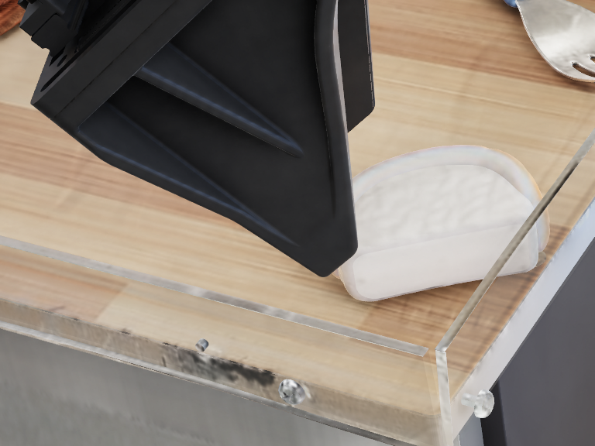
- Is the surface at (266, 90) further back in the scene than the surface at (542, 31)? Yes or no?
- no
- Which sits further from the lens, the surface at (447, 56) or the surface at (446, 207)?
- the surface at (447, 56)
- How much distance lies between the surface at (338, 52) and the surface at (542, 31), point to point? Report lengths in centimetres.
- 18.4 cm
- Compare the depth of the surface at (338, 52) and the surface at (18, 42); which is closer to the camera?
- the surface at (338, 52)
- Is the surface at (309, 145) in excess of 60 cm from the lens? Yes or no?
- no
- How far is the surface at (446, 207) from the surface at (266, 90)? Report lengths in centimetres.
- 8.8 cm
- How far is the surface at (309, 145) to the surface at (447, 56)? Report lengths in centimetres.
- 17.2 cm
